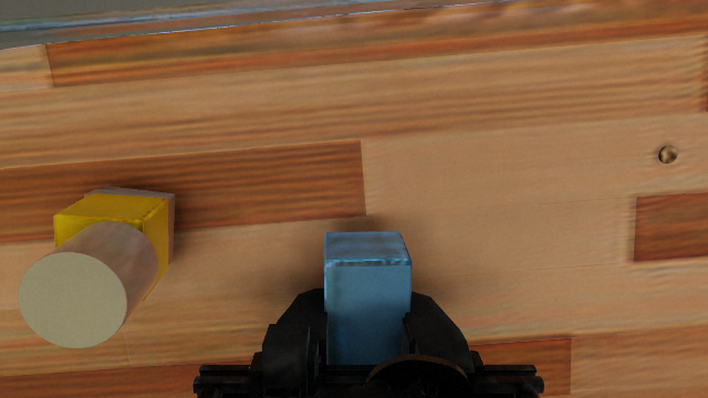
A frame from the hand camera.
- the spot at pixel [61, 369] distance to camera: 23.8 centimeters.
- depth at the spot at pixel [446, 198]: 21.8 centimeters.
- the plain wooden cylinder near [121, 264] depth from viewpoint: 15.3 centimeters.
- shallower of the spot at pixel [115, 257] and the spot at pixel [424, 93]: The spot at pixel [115, 257].
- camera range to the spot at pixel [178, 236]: 22.2 centimeters.
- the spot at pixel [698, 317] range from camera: 23.0 centimeters.
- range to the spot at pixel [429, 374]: 14.0 centimeters.
